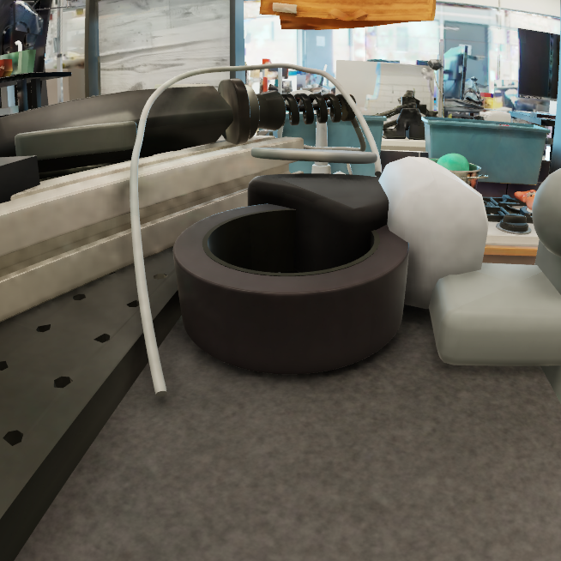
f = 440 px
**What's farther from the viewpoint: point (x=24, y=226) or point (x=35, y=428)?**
point (x=24, y=226)

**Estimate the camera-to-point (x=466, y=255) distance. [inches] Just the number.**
6.0

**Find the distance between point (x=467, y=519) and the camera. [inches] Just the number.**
3.4

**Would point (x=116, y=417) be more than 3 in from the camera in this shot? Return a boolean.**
true

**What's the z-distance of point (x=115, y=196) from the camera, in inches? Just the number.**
6.9

